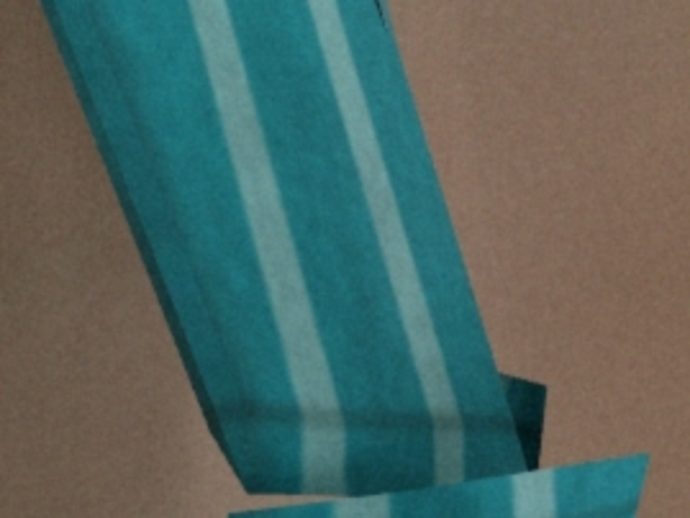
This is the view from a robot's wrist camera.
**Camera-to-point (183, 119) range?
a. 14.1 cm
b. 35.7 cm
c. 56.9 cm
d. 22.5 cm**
a.

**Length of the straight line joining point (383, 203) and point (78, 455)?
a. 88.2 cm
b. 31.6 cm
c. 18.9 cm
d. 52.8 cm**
d.

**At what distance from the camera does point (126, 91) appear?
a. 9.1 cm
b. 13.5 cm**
b.

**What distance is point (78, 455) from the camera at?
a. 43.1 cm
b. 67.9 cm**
b.

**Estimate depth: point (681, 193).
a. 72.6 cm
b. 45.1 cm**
a.

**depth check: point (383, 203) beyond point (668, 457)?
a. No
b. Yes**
a.

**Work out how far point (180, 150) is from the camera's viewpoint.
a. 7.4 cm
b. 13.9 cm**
b.

